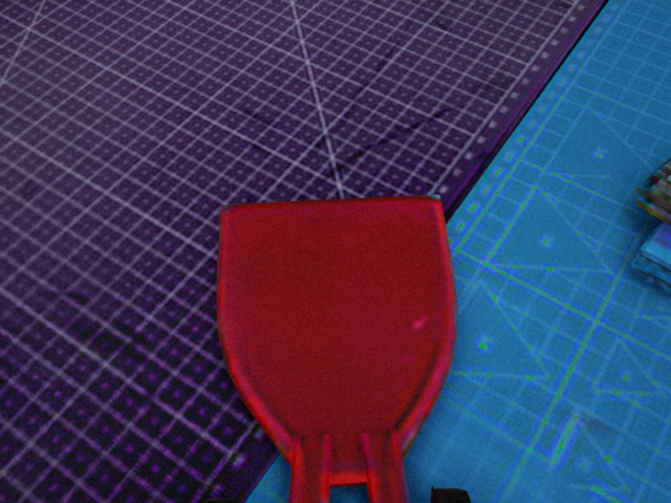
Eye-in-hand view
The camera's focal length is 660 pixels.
Is the point at (203, 316) or is the point at (559, 58) the farther one from the camera?
Answer:
the point at (559, 58)
Okay, the red plastic scraper located at (317, 383) versus the point at (232, 8): which one's closer to the camera?
Answer:
the red plastic scraper located at (317, 383)
is the point at (580, 110) more distant from the lens than the point at (266, 425)
Yes or no?
Answer:
yes
How distant is the point at (284, 183) from the red plastic scraper located at (317, 383)?
Answer:
approx. 8.2 cm
What is the true 3D distance from the point at (580, 110) to the point at (447, 148)?
Answer:
approx. 5.8 cm
From where this photo was taken, how far away is the point at (284, 183)?
Answer:
approx. 24.4 cm
What is the true 3D distance from the point at (232, 8) to the point at (559, 58)?
Answer:
approx. 14.8 cm
How far off is the point at (447, 148) from whoever took this picture?
Answer:
approx. 25.3 cm
